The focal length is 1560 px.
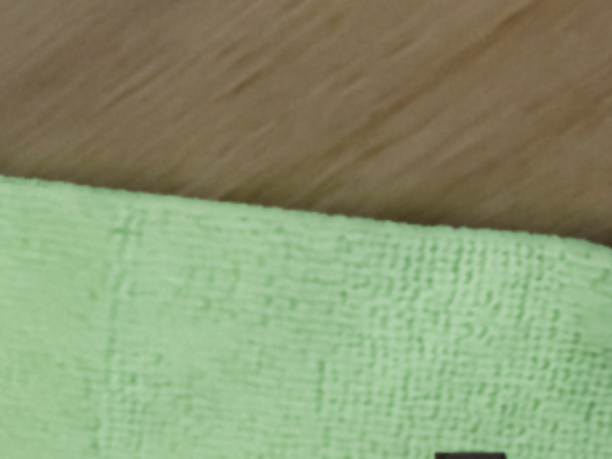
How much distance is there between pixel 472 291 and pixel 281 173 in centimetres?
3.9

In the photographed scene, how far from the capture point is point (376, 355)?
27.8 centimetres

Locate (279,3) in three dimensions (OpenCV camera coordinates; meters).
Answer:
(-0.004, -0.038, 0.265)

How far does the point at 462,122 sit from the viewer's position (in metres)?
0.269

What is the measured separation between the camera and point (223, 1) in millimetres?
265

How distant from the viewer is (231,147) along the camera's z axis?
10.70 inches

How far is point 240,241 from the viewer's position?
10.78 inches

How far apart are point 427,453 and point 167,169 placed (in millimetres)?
70

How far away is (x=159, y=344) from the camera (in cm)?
27.9

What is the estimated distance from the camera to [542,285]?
0.273 meters

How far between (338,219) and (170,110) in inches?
1.37

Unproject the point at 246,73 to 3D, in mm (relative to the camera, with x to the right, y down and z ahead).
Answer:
(-10, -27, 268)

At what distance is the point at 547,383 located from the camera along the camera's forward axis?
27.9 centimetres

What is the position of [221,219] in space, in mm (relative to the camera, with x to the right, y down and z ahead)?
(-15, -2, 273)

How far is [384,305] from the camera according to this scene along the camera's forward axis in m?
0.274
